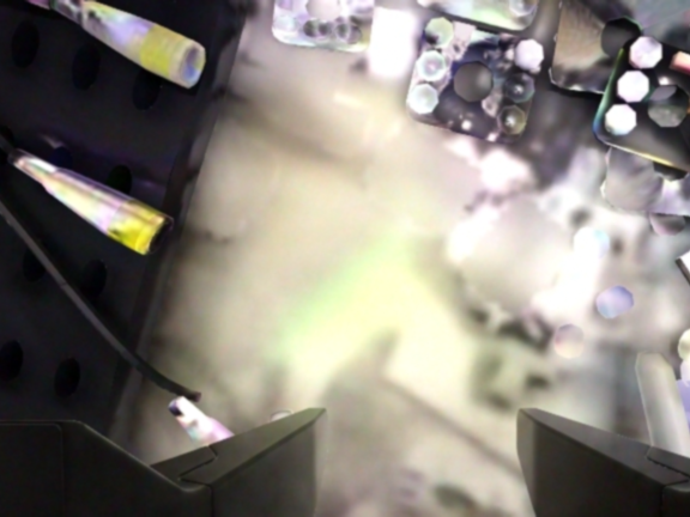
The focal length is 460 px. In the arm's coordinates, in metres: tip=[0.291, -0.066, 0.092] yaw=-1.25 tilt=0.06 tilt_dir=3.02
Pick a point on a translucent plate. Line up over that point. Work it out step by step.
Translucent plate: at (295, 22)
Spot straight below the gripper: (421, 338)
Error right in the image ≈ -0.046 m
Error up in the image ≈ 0.118 m
Image right, in the arm's axes = (cos(yaw), sin(yaw)) = (cos(-1.25), sin(-1.25)) = (0.315, -0.949)
Image up, in the arm's axes = (-sin(yaw), cos(yaw)) = (0.949, 0.315)
Move = error right × image right + error up × image up = -0.046 × (0.315, -0.949) + 0.118 × (0.949, 0.315) = (0.097, 0.081) m
Target = tip + move = (0.291, -0.066) + (0.097, 0.081) = (0.388, 0.015) m
Length of the move = √(0.097² + 0.081²) = 0.126 m
Lined up before moving (within 0.02 m)? 0.126 ≥ 0.02, so no
